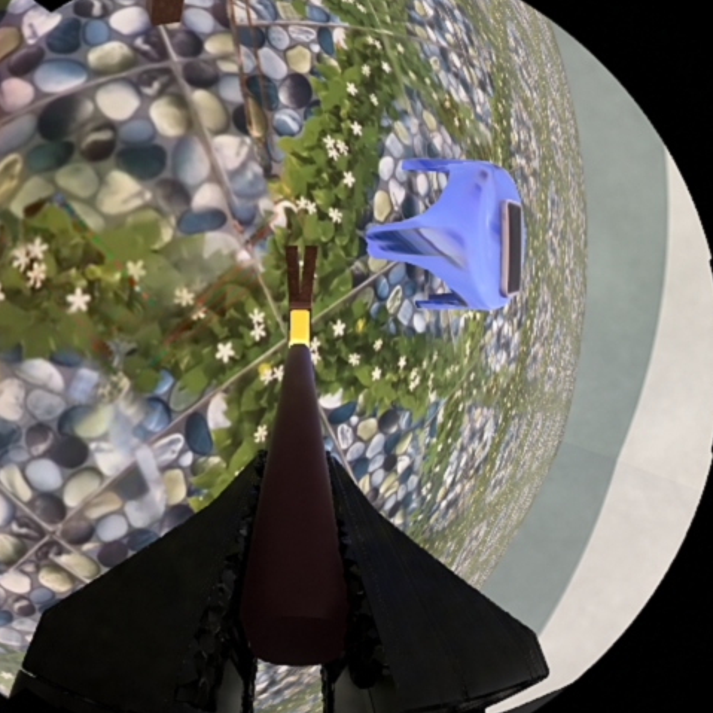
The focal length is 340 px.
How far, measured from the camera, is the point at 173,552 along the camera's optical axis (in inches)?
1.56

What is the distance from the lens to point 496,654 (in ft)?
0.09

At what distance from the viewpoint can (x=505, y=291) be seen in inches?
17.61

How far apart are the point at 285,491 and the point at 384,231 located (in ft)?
1.43

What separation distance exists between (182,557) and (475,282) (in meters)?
0.43

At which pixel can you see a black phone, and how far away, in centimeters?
(505, 210), 40.9 centimeters

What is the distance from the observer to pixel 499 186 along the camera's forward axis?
0.41 metres

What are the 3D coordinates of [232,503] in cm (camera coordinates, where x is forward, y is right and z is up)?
(5.9, -2.3, -2.8)

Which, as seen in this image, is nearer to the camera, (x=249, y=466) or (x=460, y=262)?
(x=249, y=466)

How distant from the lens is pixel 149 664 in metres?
0.02

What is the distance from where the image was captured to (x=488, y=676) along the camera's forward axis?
0.02 m

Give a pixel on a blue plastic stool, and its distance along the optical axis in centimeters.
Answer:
(454, 222), 38.7 centimeters

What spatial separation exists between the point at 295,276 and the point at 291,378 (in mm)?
182

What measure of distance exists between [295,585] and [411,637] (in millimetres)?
18

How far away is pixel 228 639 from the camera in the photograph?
0.116ft

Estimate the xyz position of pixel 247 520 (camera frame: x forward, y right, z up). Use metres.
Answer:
(0.056, -0.020, -0.030)

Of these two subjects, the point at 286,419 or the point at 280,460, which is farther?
the point at 286,419

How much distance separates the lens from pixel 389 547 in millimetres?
50

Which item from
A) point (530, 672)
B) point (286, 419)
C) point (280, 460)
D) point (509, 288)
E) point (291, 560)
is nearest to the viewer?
point (530, 672)
